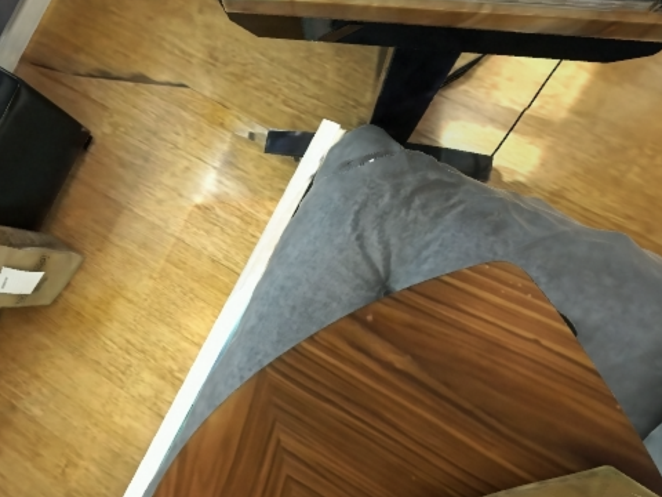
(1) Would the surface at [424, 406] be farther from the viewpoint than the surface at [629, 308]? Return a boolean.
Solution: False
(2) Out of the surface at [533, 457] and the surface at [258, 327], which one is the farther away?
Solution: Farther: the surface at [258, 327]
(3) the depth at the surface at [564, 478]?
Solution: Close to 23.1 cm.
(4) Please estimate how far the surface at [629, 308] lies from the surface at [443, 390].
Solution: approx 64.3 cm
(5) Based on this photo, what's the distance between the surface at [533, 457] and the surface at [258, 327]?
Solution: Approximately 55.2 cm.
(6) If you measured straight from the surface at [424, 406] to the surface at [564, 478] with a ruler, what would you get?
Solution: It's about 8.3 cm.
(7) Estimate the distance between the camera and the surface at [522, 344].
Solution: I'd say 24.4 cm.
